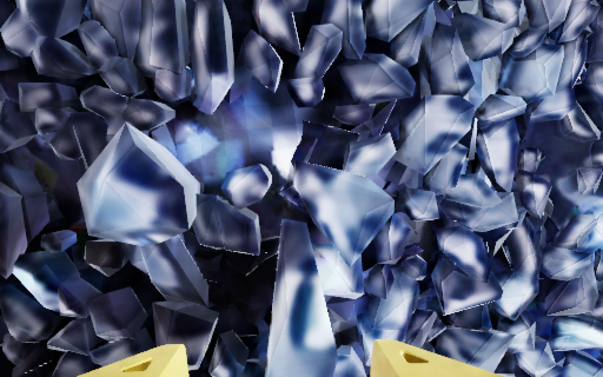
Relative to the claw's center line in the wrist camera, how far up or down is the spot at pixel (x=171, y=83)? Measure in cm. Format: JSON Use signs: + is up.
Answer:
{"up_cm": 6.3}
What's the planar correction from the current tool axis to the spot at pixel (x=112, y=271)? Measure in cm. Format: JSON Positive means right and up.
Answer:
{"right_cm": -5.5, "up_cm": 0.4}
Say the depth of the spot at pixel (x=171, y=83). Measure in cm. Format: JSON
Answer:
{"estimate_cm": 9.8}
